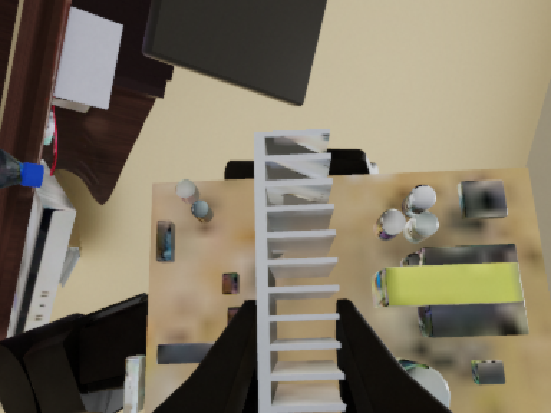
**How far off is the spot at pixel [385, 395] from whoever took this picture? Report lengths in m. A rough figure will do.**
0.07 m

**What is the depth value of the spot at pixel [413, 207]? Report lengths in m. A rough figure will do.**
0.13 m

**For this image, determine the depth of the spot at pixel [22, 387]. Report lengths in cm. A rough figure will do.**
43 cm

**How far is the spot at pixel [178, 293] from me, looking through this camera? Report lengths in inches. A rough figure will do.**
6 in

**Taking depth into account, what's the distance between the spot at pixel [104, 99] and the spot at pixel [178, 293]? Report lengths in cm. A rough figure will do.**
60 cm

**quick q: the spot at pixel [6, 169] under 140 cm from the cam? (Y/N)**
Y

